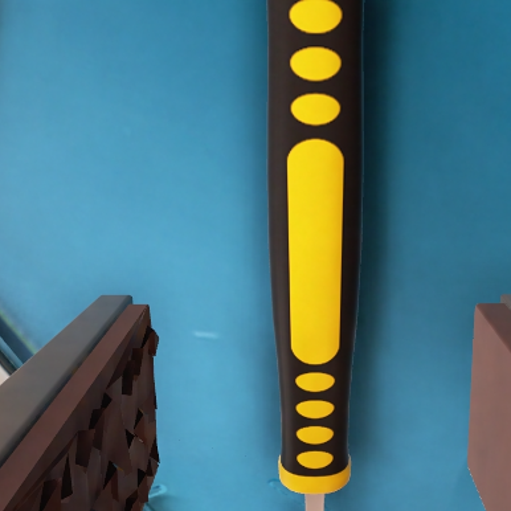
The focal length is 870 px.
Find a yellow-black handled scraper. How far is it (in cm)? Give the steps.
Position in the image: (306, 351)
Endpoints: (271, 309), (357, 309)
Size in pixels = 357 - 271 = 86 px
True size ≈ 1.1 cm
Distance from the camera = focal length × true size / size in pixels = 870 × 1.1 / 86 = 11.1 cm
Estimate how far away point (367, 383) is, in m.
0.128
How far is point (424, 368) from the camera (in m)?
0.126
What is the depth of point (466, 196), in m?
0.109
